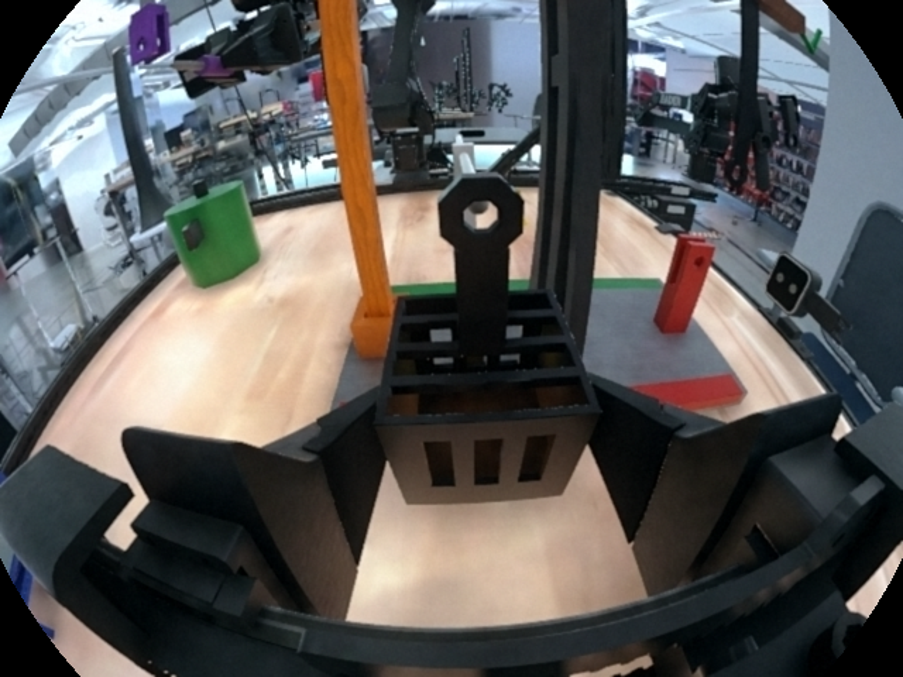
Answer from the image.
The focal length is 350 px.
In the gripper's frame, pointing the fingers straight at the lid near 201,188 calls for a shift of 11.8 inches left and 4.5 inches up.
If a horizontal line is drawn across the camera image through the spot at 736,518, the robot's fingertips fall above it.
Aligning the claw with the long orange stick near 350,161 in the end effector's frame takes 2.3 inches left and 3.3 inches up.
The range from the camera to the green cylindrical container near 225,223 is 12.3 inches.
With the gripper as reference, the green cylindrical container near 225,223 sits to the left.
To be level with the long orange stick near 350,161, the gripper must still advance 2.6 inches.
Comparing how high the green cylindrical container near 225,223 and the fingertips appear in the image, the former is higher.
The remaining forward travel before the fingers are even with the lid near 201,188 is 9.6 inches.
